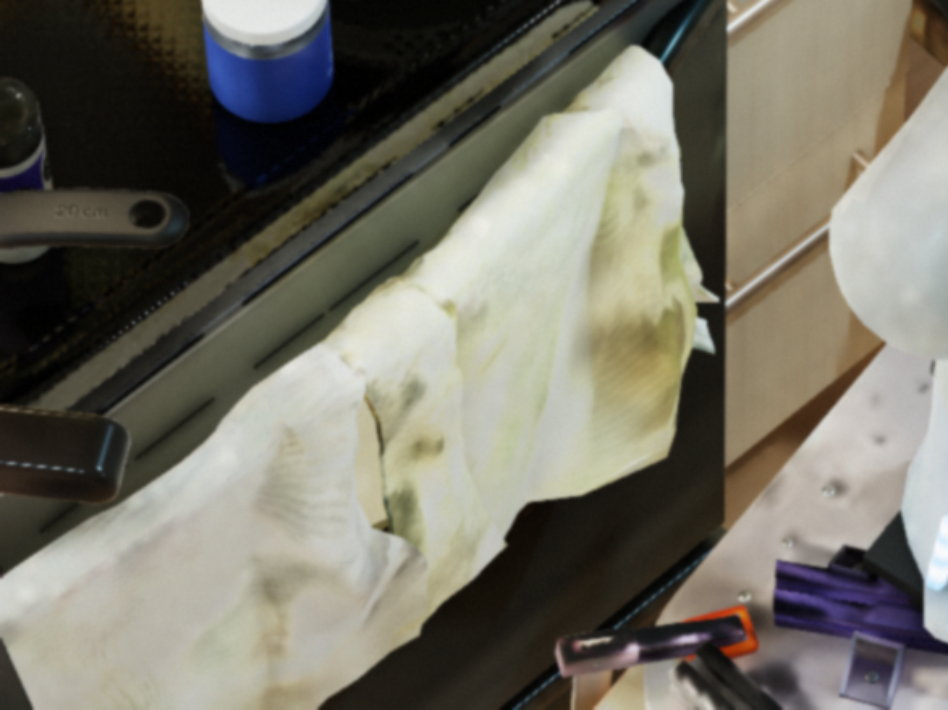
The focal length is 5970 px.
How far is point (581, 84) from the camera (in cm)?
326.3
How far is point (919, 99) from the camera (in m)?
4.281
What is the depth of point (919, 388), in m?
3.255
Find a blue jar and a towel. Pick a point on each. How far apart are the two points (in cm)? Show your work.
Blue jar: pixel (300, 84), depth ≈ 313.0 cm
Towel: pixel (455, 353), depth ≈ 319.2 cm
Difference across the image ≈ 16.2 cm
Depth difference = 319.2 − 313.0 = 6.2 cm
Straight-line distance = √(difference across the image² + depth difference²) = √(16.2² + 6.2²) = 17.3 cm
